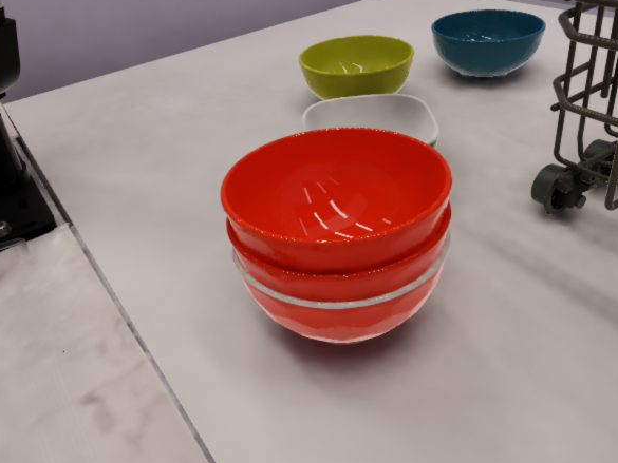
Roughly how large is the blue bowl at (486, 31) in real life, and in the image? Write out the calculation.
Actual size ~ 10.3 cm
Edge pixels: (434, 44), (539, 44)
Size in pixels = 539 - 434 = 105 px
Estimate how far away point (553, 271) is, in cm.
33.5
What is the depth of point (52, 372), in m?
0.30
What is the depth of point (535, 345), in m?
0.29
